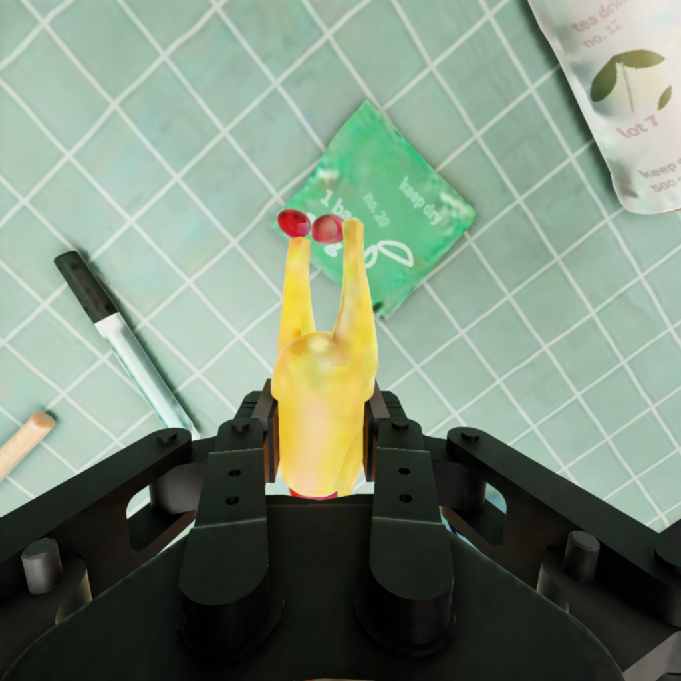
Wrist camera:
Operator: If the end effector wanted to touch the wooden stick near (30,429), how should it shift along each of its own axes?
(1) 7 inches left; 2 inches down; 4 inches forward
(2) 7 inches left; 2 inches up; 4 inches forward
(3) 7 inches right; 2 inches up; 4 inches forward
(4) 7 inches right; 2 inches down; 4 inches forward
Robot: 1
